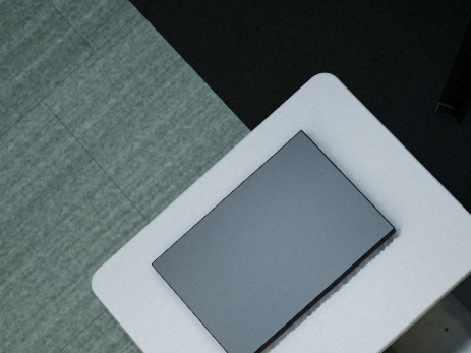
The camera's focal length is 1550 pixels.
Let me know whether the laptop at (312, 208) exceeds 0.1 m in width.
yep
